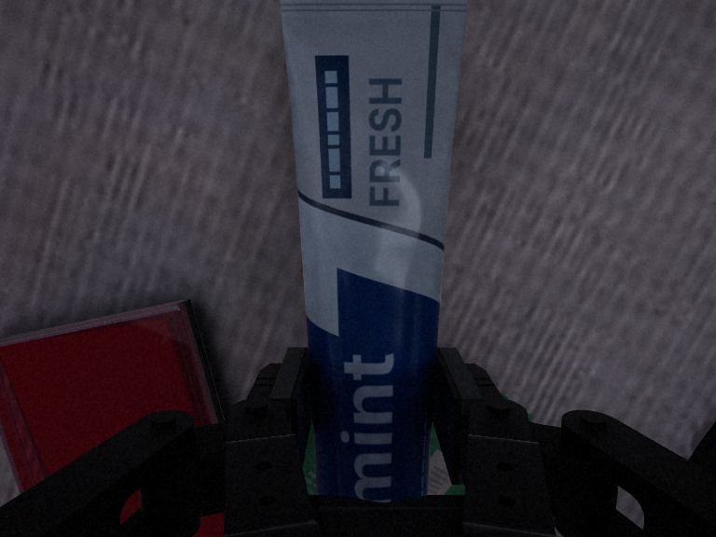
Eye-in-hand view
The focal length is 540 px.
Between the surface at x=253, y=432 and the surface at x=333, y=464, the lens is nearest to the surface at x=253, y=432.
Between the surface at x=401, y=76 and the surface at x=420, y=514, the lens is nearest to the surface at x=420, y=514.
Between the surface at x=535, y=502 and the surface at x=377, y=466, the lens is nearest to the surface at x=535, y=502.
From where the picture was taken, the surface at x=406, y=450 is about 145 millimeters away.
